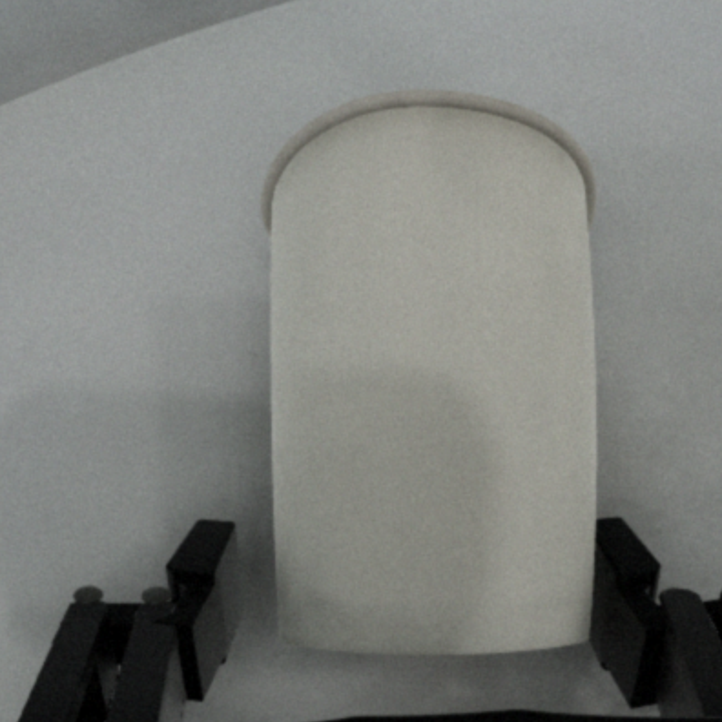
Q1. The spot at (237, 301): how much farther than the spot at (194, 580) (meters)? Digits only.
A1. 0.070

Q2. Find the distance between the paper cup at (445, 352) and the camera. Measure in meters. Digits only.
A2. 0.090

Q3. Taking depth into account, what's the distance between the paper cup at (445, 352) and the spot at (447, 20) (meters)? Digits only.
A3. 0.187

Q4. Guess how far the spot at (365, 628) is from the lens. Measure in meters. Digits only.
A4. 0.084

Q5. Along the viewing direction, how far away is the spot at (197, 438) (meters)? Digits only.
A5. 0.147

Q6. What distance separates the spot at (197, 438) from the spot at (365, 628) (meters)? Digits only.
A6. 0.076

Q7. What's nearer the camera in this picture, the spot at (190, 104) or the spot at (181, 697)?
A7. spot at (181, 697)

